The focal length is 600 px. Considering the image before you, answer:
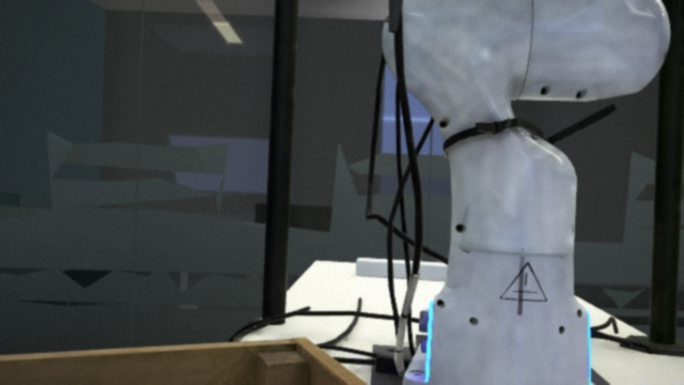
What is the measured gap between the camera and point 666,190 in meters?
0.829

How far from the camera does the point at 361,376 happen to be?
2.132 feet

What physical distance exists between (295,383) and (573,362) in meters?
0.325

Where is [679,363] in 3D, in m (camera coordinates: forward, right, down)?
(0.773, 0.435, 0.220)

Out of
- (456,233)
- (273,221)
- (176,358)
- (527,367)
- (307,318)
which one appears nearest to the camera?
(176,358)

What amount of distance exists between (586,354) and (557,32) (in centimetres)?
28.6

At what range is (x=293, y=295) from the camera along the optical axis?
1.098 m

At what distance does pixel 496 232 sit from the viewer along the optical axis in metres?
0.515

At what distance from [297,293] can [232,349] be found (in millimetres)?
822

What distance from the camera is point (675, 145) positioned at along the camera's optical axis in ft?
2.708

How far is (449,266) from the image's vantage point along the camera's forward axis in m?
0.561

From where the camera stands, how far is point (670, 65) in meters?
0.826

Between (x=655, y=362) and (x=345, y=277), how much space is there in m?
0.700

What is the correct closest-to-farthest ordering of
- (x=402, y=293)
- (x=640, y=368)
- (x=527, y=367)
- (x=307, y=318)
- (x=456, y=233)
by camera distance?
(x=527, y=367), (x=456, y=233), (x=640, y=368), (x=307, y=318), (x=402, y=293)

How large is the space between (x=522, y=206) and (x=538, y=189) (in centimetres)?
2.0

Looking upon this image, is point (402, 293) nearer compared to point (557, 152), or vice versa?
point (557, 152)

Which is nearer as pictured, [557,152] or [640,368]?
[557,152]

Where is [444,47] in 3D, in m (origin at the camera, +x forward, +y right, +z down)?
(0.521, 0.089, -0.126)

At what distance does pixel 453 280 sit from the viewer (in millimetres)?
548

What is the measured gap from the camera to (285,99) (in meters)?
0.864

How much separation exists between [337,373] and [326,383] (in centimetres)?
1.3

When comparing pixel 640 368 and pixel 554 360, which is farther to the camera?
pixel 640 368

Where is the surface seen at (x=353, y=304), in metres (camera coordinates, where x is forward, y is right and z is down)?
(1.048, 0.020, 0.195)
